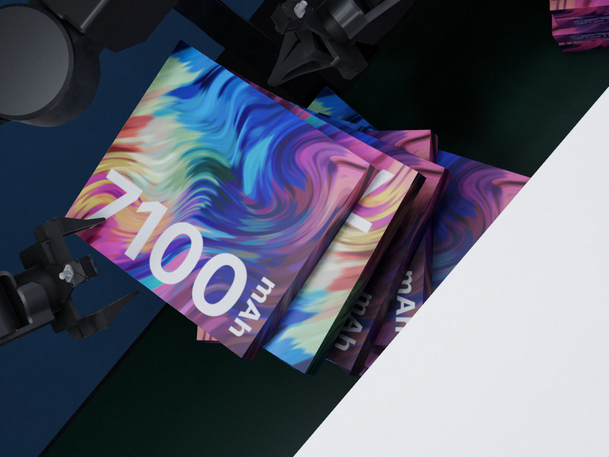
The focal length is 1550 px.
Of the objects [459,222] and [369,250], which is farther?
[459,222]

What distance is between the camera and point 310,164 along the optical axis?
5.697ft

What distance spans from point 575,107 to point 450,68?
18.3cm

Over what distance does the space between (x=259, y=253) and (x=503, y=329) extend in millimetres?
325

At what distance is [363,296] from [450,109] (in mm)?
409

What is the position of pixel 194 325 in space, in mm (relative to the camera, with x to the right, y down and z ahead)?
(-154, 137, 2182)

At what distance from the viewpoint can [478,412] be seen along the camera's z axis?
1537 mm

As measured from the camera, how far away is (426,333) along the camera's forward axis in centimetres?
156.8

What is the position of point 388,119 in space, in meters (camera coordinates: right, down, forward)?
(0.116, -0.150, 2.136)

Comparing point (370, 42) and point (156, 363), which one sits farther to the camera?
point (156, 363)

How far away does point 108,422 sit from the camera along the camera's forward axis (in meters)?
2.202

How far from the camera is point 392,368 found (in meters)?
1.574

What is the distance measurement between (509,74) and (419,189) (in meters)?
0.393

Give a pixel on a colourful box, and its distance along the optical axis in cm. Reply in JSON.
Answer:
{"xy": [601, 34], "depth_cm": 199.0}

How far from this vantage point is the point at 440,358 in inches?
61.39

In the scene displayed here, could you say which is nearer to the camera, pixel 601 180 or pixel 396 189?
pixel 601 180

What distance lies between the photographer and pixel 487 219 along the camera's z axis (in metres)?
1.843

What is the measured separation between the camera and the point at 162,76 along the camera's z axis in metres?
1.817
